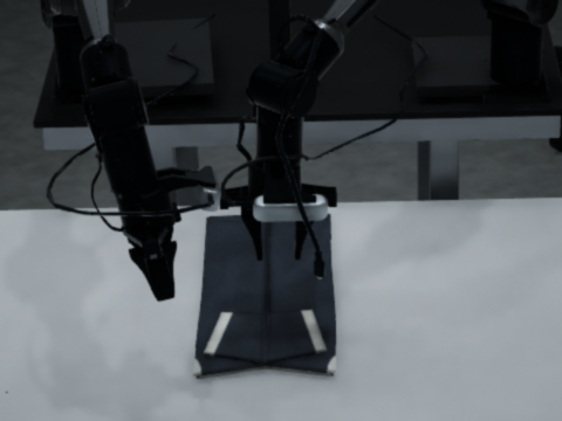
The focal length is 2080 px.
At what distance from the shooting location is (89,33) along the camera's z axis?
96.48 inches

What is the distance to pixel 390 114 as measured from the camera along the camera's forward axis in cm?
286.9

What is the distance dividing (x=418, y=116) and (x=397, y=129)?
0.131ft

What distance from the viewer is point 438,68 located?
293.6 cm

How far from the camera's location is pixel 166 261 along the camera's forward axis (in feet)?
7.908

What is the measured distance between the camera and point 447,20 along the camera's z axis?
314.8 cm

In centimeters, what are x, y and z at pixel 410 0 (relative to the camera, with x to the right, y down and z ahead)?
(20.0, -32.6, 322.2)

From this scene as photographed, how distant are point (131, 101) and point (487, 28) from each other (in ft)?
2.991

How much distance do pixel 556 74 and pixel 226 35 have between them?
1.662 ft

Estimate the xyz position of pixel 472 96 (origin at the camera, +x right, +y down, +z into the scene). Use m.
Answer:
(0.267, -0.159, 2.905)

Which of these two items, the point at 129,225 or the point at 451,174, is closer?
the point at 129,225

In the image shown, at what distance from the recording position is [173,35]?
3.040 metres

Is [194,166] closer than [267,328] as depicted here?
No

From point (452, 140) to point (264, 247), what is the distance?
329 mm

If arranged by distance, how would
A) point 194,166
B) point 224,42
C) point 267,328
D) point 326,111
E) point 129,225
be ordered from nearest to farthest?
point 129,225 → point 267,328 → point 326,111 → point 224,42 → point 194,166

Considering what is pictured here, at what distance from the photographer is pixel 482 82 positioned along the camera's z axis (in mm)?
2889

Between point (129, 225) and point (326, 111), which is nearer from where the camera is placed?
point (129, 225)

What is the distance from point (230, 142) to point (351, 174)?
1.703 metres

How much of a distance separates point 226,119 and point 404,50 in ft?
1.081

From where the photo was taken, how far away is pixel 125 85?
236.0cm

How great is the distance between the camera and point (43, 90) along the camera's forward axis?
9.749 ft

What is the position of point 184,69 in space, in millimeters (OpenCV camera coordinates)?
(-136, -199, 2932)

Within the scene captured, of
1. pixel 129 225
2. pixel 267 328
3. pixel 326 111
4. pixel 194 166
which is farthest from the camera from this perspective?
pixel 194 166
